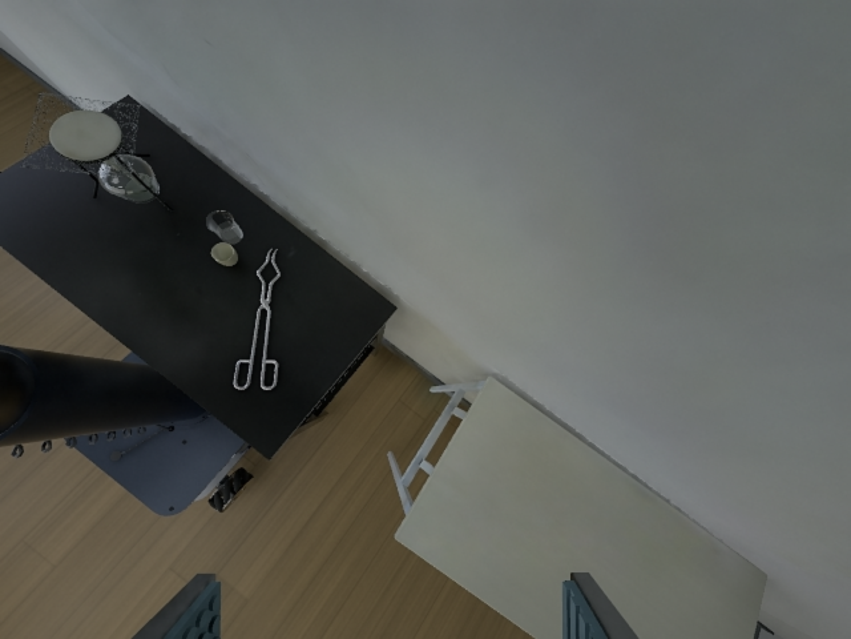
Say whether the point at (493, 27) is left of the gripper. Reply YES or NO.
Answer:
NO.
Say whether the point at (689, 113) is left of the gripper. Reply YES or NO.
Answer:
NO.
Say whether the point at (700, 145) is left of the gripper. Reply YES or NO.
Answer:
NO.
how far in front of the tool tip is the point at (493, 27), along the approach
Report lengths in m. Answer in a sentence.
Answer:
Moving straight along its axis, the tool tip reaches the level of the point at (493, 27) after 0.095 metres.
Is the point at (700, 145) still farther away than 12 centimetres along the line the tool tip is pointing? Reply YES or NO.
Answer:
NO.
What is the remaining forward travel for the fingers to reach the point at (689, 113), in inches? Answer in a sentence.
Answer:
The fingertips would draw level with the point at (689, 113) after a forward move of 2.9 inches.
